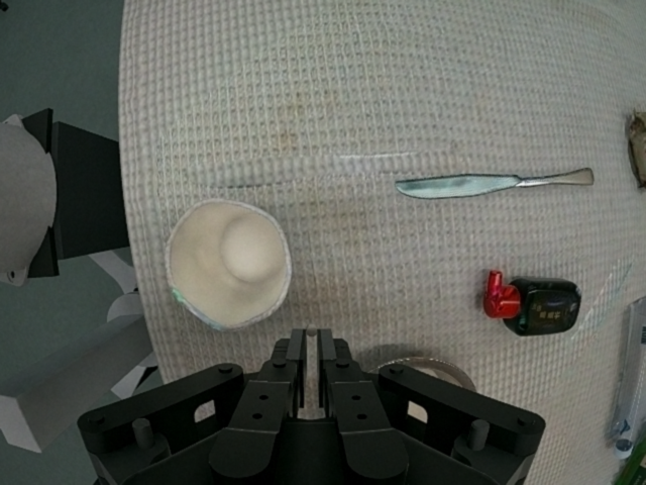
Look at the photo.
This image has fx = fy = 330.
[request] Please estimate how far the black bottle located at (532, 318) lies ahead of the gripper tips along its pointing axis. Report lengths in inches.
[reply] 3.2 inches
[request] Tell me the up/down offset of the white paper cup located at (239, 259) relative to the end effector's line of sight in the wrist image. Report lengths in inches.
[reply] 1.1 inches up
[request] how far do I still have to push forward to be even with the silver metal knife located at (461, 189)
Report lengths in inches.
[reply] 4.5 inches
[request] Before grasping, in my camera's picture, do I need to go up or down to point straight at the silver metal knife located at (461, 189)?
[reply] up
